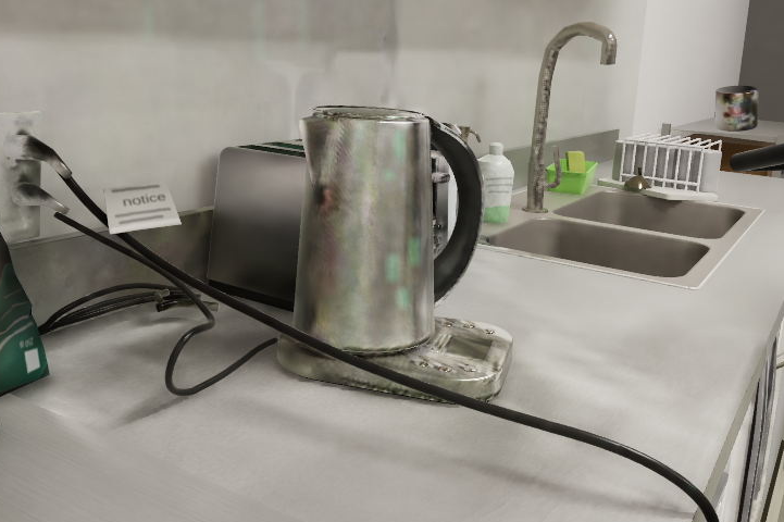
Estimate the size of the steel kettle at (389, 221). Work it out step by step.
Physical size ≈ 23.2 cm
Opposite edges: (385, 354), (393, 108)
Size in the image = √((393 − 385)² + (354 − 108)²) = 246 px
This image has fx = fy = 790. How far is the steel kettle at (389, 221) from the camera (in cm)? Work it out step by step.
Distance = focal length × physical size ÷ size in the image = 790 × 23.2 ÷ 246 = 74.5 cm
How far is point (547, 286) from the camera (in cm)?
110.4
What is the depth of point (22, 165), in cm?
78.5
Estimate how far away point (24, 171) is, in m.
0.788
